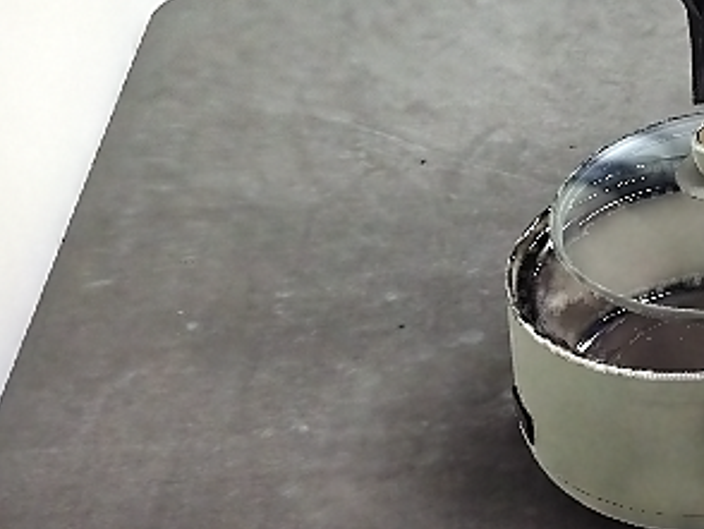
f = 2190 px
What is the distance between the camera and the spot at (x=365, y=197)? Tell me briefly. Looking through the camera, the spot at (x=365, y=197) is about 170 centimeters away.
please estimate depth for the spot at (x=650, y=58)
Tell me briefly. From the lens, the spot at (x=650, y=58) is about 180 centimeters away.
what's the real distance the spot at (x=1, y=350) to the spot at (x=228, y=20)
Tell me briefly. The distance from the spot at (x=1, y=350) to the spot at (x=228, y=20) is 52 centimeters.
